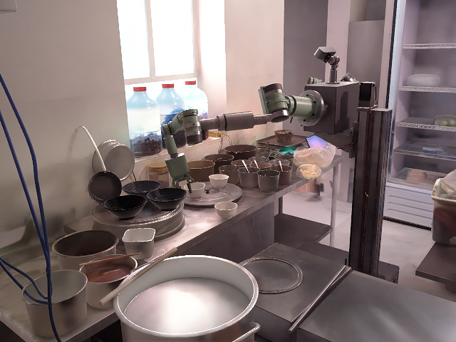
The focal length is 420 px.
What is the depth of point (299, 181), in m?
2.568
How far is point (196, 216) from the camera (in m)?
2.075
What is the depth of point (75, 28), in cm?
189.8
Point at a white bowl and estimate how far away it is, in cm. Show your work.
Position in the image: (222, 209)
Edges: (216, 210), (235, 210)
Apparent size = 235 - 216 = 19 px
Physical size ≈ 9.5 cm
Distance = focal length * physical size / apparent size = 420 * 9.5 / 19 = 210.0 cm
